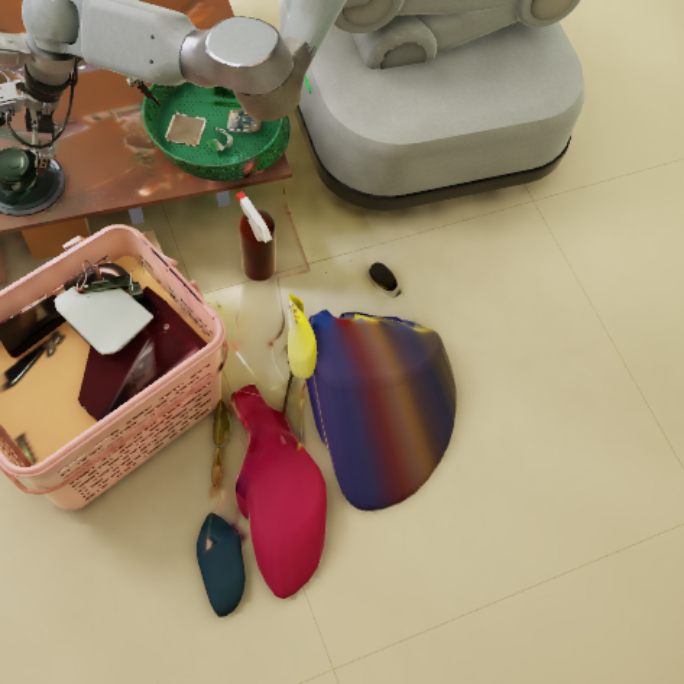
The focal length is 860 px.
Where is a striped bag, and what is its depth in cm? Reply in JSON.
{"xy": [362, 369], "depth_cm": 161.3}
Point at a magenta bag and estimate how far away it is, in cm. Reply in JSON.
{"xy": [289, 498], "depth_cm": 157.4}
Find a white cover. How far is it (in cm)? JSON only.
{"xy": [103, 314], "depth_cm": 147.0}
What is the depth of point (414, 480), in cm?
165.9
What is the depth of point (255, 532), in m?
1.55
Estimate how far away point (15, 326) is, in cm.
148.2
